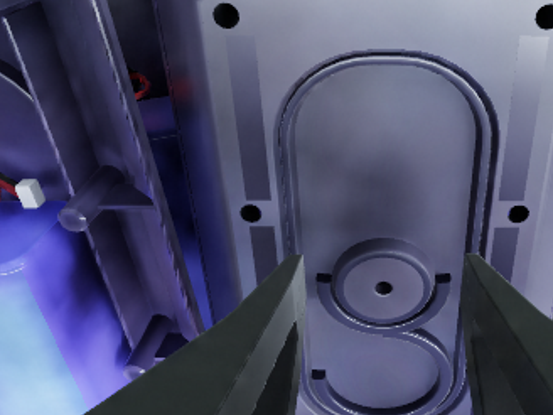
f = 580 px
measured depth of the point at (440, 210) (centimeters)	14.4
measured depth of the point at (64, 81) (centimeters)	13.7
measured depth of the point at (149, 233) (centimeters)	16.0
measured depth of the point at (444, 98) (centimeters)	12.7
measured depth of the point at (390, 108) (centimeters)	13.0
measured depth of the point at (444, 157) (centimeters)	13.5
